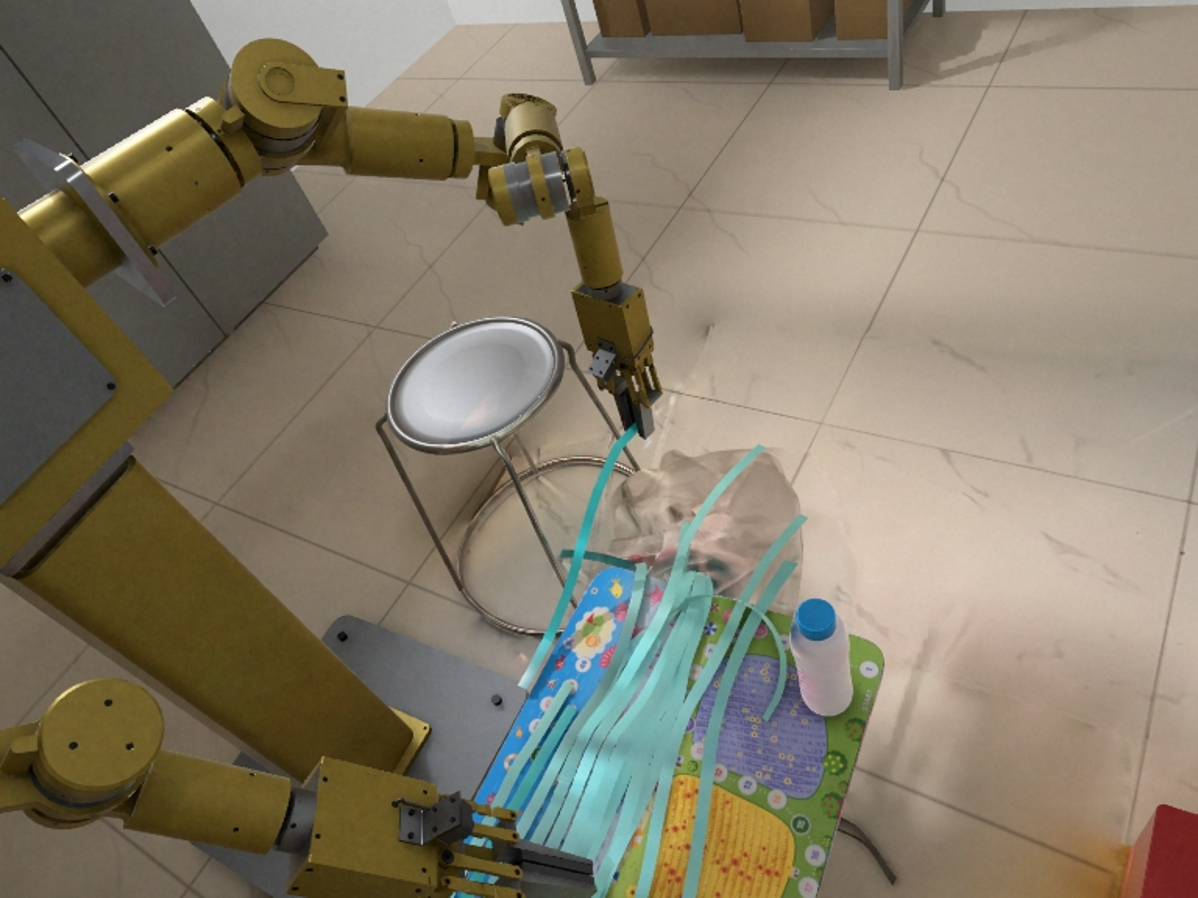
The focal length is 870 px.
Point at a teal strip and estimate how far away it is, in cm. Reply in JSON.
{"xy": [568, 583], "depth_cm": 116.7}
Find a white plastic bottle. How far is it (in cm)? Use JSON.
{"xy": [832, 689], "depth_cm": 94.8}
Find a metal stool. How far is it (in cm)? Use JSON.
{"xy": [470, 376], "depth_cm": 132.4}
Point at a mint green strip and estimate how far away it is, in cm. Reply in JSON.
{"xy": [752, 622], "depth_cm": 109.9}
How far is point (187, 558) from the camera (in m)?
0.984
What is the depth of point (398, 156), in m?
1.067
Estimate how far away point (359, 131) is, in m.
1.037
